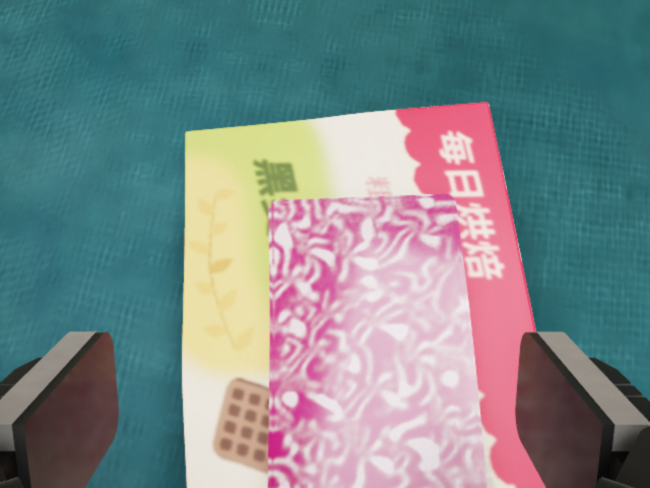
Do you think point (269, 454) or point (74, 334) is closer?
point (74, 334)

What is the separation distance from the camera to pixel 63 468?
0.102 meters

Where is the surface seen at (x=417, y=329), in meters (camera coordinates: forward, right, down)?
(0.186, 0.026, 0.024)

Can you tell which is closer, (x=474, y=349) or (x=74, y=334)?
(x=74, y=334)

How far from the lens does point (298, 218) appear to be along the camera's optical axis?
199 millimetres

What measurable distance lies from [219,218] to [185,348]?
0.134 ft

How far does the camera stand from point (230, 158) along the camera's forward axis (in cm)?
20.9

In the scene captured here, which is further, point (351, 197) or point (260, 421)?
point (351, 197)

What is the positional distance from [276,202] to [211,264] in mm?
27

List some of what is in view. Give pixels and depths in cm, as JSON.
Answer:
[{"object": "playing card", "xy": [414, 378], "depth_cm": 18.1}]

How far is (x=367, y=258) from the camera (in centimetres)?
19.4

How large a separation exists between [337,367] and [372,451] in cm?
2.4

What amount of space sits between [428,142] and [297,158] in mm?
42

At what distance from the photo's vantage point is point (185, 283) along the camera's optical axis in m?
0.195

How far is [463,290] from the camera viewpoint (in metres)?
0.190

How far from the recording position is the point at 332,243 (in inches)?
7.71

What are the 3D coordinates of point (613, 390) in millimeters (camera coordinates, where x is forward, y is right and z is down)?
(98, 43, 22)

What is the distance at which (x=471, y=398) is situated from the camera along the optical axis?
17.9 cm
